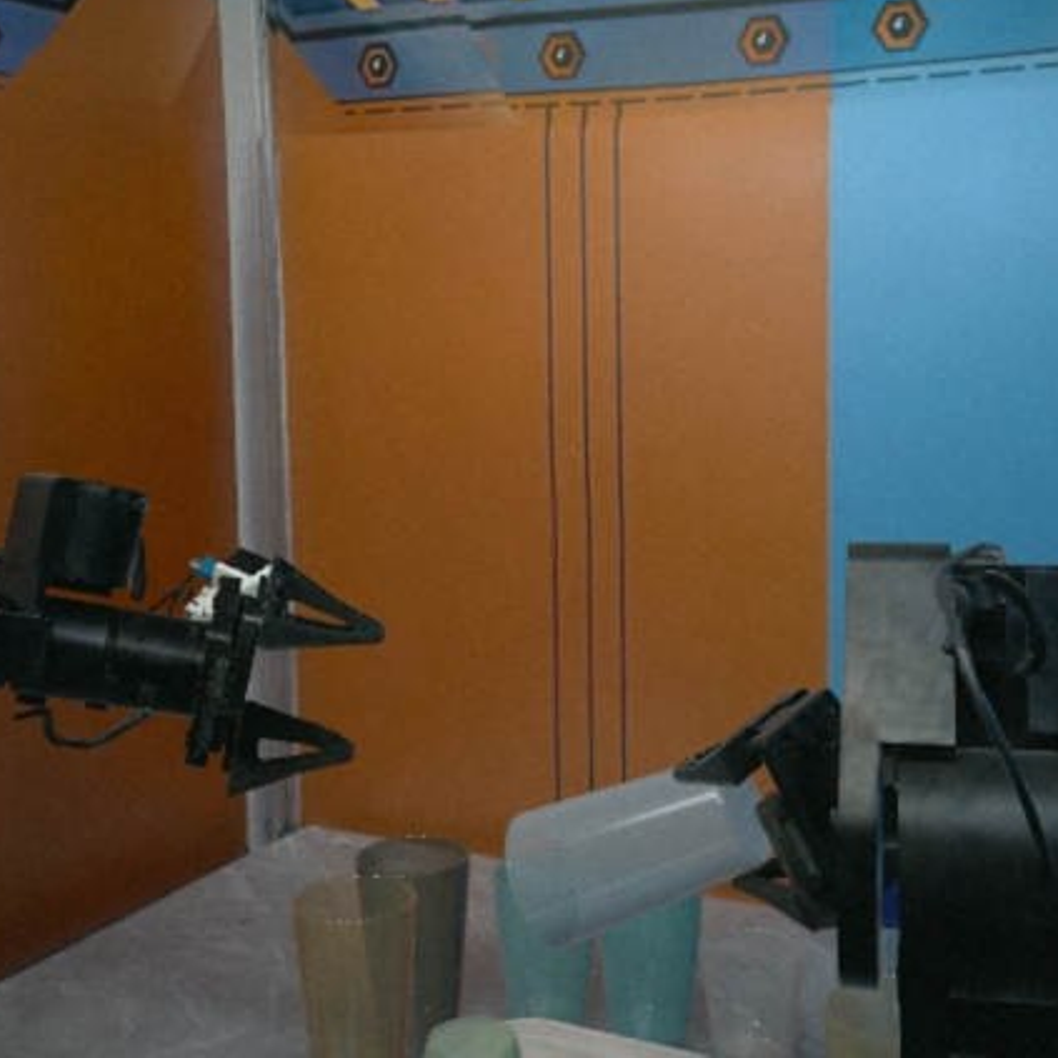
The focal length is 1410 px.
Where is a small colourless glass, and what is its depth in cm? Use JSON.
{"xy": [741, 961], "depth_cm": 103.6}
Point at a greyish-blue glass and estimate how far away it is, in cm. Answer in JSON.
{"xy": [571, 856], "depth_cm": 80.8}
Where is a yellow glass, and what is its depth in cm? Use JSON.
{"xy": [336, 924], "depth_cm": 91.2}
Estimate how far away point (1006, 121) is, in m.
1.174
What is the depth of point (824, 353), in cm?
125.3
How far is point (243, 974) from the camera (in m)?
1.157
